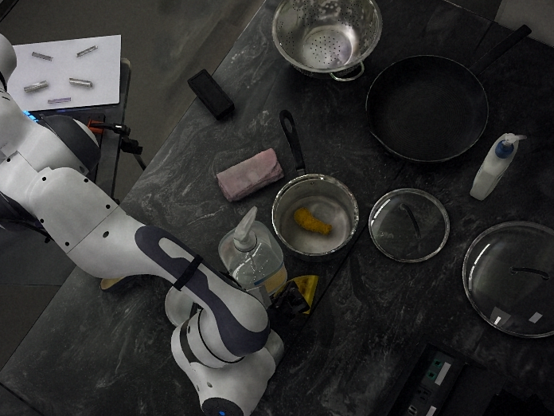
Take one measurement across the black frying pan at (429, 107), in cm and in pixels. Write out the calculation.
Real size ≈ 22.1 cm
Edges: (443, 57), (469, 148)
Size in the image = √((469 - 443)² + (148 - 57)²) = 95 px
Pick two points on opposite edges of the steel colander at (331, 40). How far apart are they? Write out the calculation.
Real size ≈ 23.2 cm
Edges: (273, 40), (378, 40)
Size in the image = 378 - 273 = 105 px
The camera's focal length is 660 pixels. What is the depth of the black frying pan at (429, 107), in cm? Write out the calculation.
Depth = focal length · real size / size in the image = 660 · 22.1 / 95 = 153.5 cm
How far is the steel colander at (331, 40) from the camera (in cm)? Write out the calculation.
Depth = focal length · real size / size in the image = 660 · 23.2 / 105 = 145.8 cm
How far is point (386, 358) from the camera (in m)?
1.337
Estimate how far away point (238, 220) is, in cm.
146.9
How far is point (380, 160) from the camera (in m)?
1.477
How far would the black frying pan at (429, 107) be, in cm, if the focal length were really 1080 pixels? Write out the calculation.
Depth = focal length · real size / size in the image = 1080 · 22.1 / 95 = 251.2 cm
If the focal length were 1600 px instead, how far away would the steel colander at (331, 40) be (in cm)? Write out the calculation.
Depth = focal length · real size / size in the image = 1600 · 23.2 / 105 = 353.5 cm
